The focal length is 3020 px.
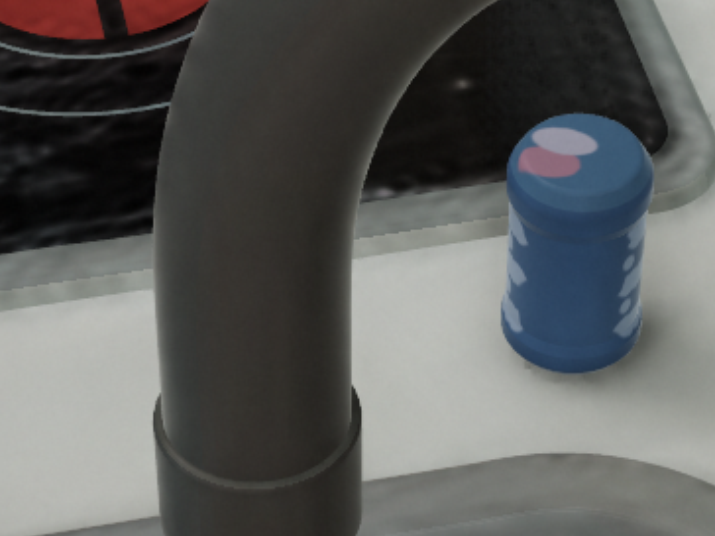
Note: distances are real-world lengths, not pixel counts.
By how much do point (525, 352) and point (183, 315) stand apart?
0.154m

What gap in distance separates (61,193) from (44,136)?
14 millimetres

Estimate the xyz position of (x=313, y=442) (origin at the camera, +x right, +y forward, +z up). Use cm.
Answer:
(-0.5, 32.4, -1.9)

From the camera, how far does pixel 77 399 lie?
1.502 feet

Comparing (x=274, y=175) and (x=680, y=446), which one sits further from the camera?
(x=680, y=446)

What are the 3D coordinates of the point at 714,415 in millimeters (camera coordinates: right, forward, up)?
(54, 455, -22)

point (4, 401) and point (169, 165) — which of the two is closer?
point (169, 165)

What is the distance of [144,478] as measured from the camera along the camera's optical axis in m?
0.446

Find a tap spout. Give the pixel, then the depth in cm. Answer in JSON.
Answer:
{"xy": [242, 128], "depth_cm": 29.0}

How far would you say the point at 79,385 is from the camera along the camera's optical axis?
0.460 m

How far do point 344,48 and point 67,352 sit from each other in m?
0.193

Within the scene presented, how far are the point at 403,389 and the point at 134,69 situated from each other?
0.084 metres

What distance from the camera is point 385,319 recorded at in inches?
18.51

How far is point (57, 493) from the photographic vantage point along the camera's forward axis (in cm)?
44.4

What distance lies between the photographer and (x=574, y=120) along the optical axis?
447 millimetres

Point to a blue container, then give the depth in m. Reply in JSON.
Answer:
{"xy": [576, 250], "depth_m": 0.442}

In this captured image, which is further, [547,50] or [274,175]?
[547,50]

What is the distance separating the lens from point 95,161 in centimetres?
49.1

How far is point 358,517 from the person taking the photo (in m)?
0.340
